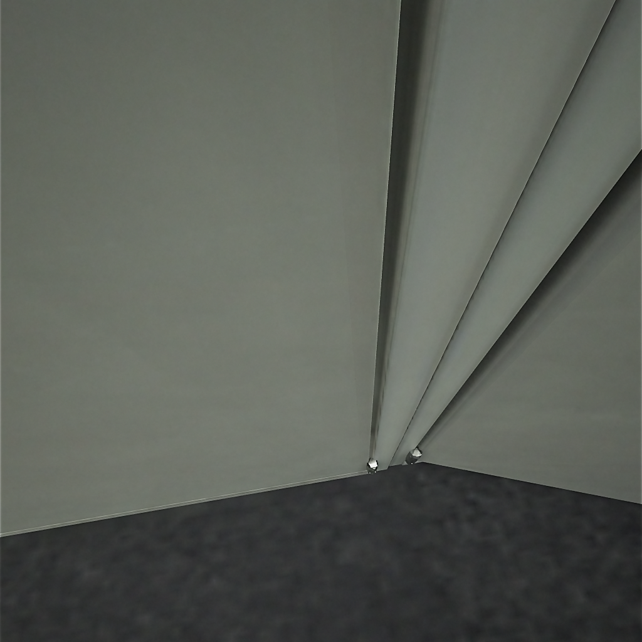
Is the spot at pixel x=612, y=57 or is the spot at pixel x=605, y=338 the farther one from the camera?

the spot at pixel x=605, y=338

Please estimate how far the spot at pixel x=225, y=629 lies from the spot at pixel x=605, y=338. (Unit: cm)

51.7 centimeters

From the camera, how far is the spot at pixel x=225, y=629 in cm?

44.9 centimeters

So how far away from us is the spot at pixel x=222, y=617 in this picture in cm?

45.4 centimeters

From the camera, how far is the spot at pixel x=432, y=563 in cm?

45.6 centimeters

Where along the depth axis is the spot at pixel x=313, y=493, counting from the camera in cm?

50.4 centimeters

Is the spot at pixel x=197, y=241 out past 9 centimeters from the camera? Write 1 for yes and 0 for no.

0

